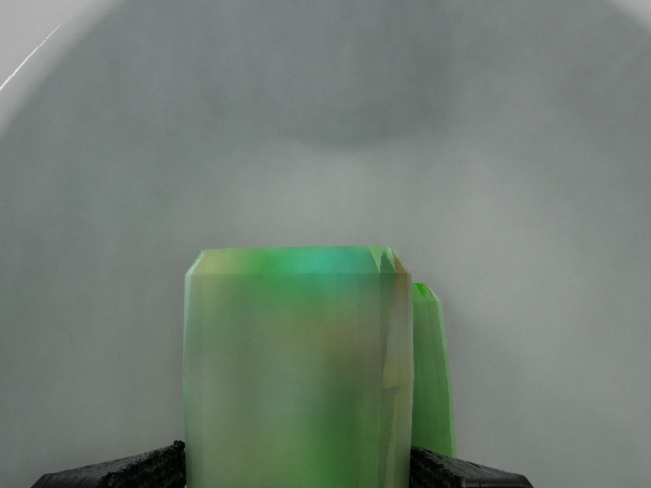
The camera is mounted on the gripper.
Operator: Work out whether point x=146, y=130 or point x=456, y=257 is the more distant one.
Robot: point x=456, y=257
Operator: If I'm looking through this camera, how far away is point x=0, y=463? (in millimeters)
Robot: 147
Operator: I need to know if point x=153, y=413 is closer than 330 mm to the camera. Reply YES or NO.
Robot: YES
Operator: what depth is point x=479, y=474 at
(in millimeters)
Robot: 134
